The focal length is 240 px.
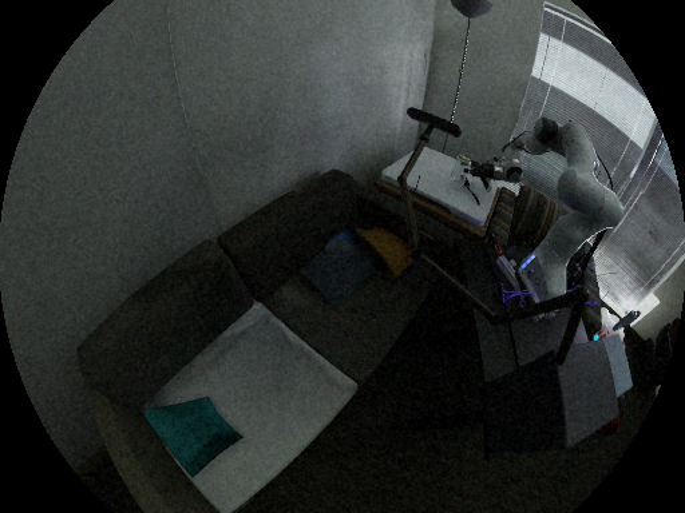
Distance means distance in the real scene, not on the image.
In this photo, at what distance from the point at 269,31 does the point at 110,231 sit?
2.627 feet

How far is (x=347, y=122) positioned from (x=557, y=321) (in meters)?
1.27

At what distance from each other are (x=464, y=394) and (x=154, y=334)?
4.863ft

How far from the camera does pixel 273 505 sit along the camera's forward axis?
65.5cm

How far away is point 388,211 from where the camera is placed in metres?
1.07

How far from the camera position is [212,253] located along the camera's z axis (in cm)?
71.7

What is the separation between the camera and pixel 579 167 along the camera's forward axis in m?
0.36

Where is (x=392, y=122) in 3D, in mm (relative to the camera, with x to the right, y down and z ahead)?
(342, -916, 1413)

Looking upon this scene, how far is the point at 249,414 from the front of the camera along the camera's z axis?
63.9 cm

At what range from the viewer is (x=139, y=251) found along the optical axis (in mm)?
577

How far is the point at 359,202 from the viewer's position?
3.812 ft

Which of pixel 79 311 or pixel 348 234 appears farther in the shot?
pixel 348 234

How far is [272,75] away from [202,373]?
3.641 feet

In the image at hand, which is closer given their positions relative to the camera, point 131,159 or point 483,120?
point 131,159

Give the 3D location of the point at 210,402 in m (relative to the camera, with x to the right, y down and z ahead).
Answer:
(-0.463, 0.515, 0.631)

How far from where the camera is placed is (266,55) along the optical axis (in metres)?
0.56

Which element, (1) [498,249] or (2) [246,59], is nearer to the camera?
(2) [246,59]
